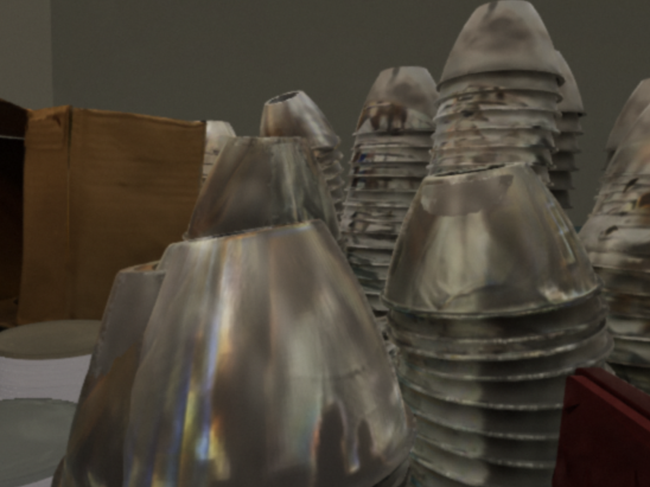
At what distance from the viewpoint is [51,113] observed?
0.379m

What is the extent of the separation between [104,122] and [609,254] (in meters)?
0.326

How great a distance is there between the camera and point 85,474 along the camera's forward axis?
0.320 ft

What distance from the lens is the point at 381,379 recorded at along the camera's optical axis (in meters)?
0.107

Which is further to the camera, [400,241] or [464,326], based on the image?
[400,241]

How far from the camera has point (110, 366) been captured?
102 mm

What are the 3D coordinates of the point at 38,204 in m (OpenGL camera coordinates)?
(-0.216, 0.030, -0.387)

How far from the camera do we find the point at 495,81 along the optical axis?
14.08 inches

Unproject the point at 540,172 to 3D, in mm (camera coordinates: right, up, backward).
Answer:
(127, 43, -365)

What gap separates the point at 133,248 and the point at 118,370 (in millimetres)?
307

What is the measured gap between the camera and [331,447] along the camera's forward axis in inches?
3.68

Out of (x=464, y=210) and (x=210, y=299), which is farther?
(x=464, y=210)

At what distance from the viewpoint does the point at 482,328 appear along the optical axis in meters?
0.194

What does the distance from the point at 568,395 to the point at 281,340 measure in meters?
0.044

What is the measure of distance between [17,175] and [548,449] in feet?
1.909

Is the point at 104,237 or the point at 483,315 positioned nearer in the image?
the point at 483,315

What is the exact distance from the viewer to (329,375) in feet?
0.318

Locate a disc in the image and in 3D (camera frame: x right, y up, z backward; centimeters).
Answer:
(56, 345), at (-15.8, -6.1, -30.4)

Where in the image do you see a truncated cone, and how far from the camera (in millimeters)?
(227, 382), 91 millimeters
